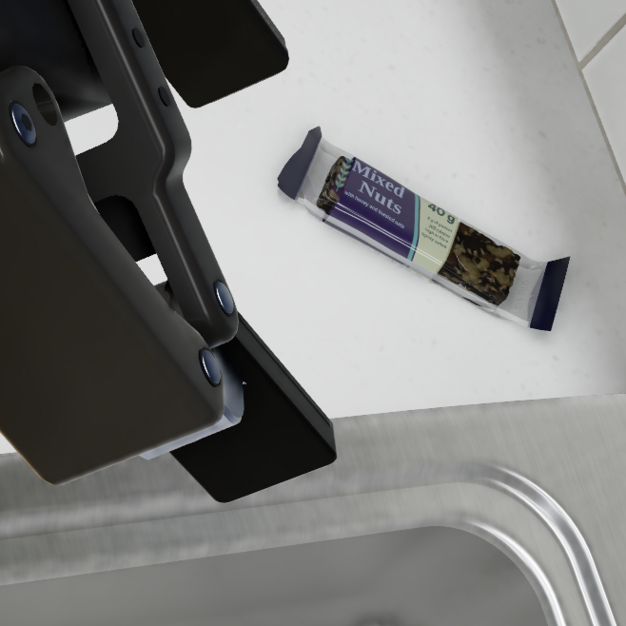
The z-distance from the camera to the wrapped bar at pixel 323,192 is 110.7 centimeters.
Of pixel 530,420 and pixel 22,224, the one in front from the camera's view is pixel 22,224.
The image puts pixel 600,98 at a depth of 122.9 centimeters.
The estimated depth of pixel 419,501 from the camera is 107.1 centimeters.
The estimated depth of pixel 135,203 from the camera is 31.4 centimeters.
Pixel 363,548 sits 107.7 centimeters from the camera.
